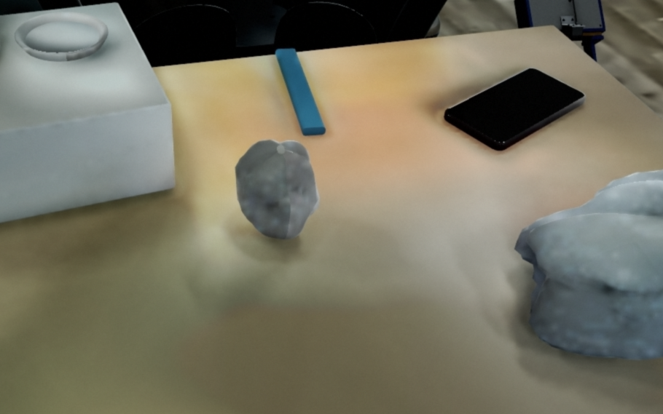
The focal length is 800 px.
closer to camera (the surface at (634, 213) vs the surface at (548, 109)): The surface at (634, 213).
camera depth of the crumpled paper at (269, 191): 58.2cm.
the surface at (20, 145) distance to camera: 58.2cm.
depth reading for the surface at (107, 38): 68.4cm.
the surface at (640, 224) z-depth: 58.5cm.
